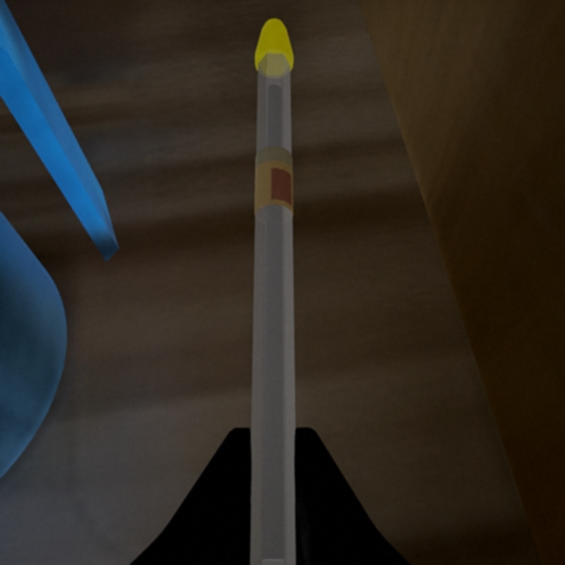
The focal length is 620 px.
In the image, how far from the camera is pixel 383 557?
0.063m

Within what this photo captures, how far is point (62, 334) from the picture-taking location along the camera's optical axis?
0.146 metres

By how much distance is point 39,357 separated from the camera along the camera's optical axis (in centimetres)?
13.1

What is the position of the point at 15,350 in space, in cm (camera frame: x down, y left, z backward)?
(1.3, 5.2, -11.9)

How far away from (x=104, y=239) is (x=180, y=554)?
0.072 m

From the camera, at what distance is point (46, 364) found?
13.6 centimetres

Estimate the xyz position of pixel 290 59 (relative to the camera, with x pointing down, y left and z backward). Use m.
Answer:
(-0.053, -0.002, -0.148)

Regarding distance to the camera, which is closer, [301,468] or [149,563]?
[149,563]

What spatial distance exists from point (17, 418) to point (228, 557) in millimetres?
77

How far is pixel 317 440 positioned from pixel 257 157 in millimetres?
66

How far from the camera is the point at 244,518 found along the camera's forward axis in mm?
85

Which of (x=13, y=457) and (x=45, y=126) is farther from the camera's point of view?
(x=13, y=457)

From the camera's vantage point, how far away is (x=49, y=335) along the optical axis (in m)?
0.137

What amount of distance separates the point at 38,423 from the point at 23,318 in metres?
0.029

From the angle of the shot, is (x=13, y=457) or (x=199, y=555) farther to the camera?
(x=13, y=457)

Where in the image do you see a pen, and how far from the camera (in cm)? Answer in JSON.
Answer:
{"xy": [271, 393], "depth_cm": 10.8}

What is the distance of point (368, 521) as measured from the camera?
71mm

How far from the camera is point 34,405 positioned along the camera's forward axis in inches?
5.24
